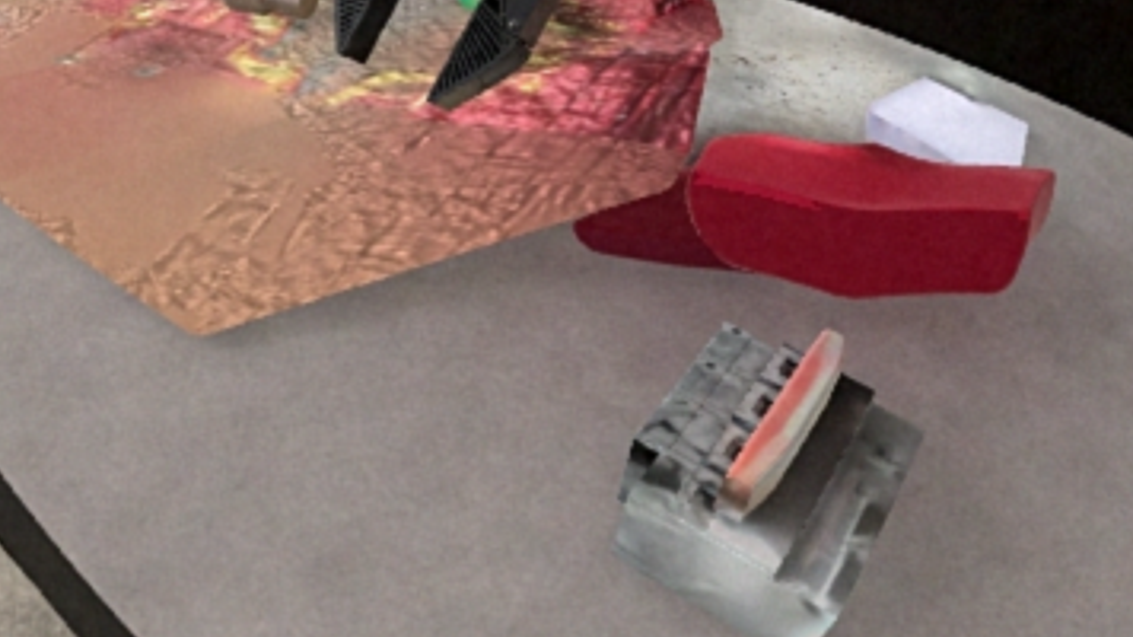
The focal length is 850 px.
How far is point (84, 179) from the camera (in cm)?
43.3
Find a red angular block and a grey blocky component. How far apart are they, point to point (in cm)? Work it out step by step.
Red angular block: pixel (822, 243), depth ≈ 40.5 cm
Grey blocky component: pixel (739, 514), depth ≈ 28.9 cm
Offset in the image plane ≈ 11.8 cm
Depth offset = 40.5 - 28.9 = 11.6 cm
Total distance = sqrt(offset in the image plane^2 + depth offset^2) = sqrt(11.8^2 + 11.6^2) = 16.5 cm
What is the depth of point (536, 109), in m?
0.508
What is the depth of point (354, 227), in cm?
42.5
